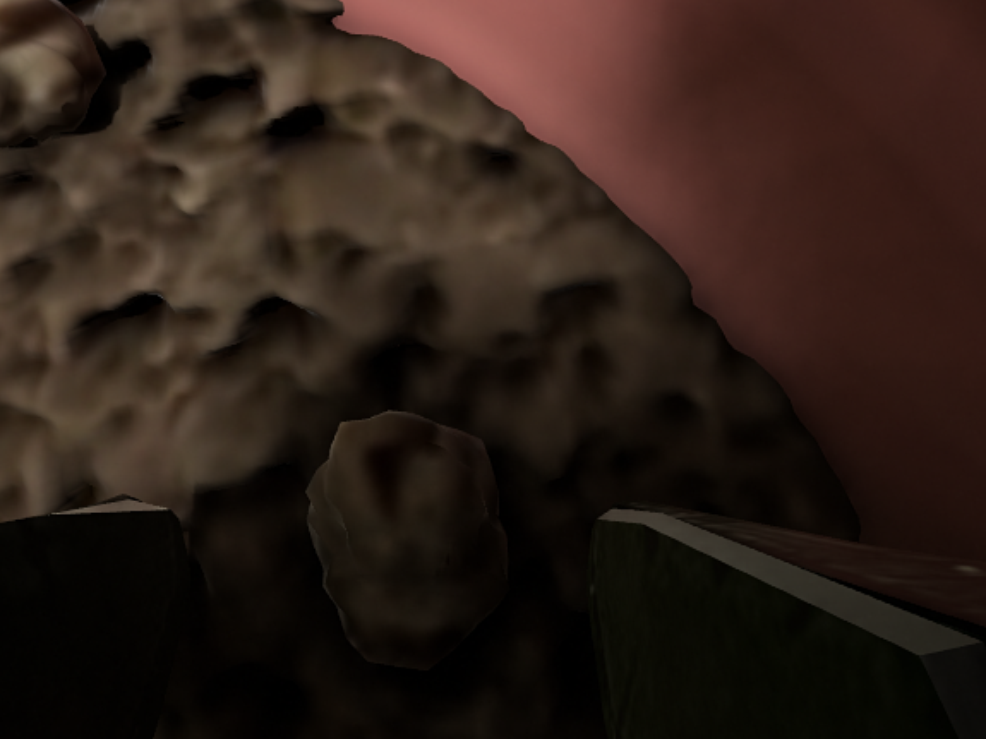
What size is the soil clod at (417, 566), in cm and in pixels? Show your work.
True size: about 2.4 cm
Endpoints: (379, 414), (441, 659)
Apparent size = sqrt((441 - 379)^2 + (659 - 414)^2) = 253 px
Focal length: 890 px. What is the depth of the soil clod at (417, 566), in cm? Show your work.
Depth = focal length * true size / apparent size = 890 * 2.4 / 253 = 8.4 cm
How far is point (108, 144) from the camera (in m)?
0.110
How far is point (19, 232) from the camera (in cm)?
10.6
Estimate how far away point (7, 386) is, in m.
0.102
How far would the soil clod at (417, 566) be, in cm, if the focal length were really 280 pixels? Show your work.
Depth = focal length * true size / apparent size = 280 * 2.4 / 253 = 2.7 cm
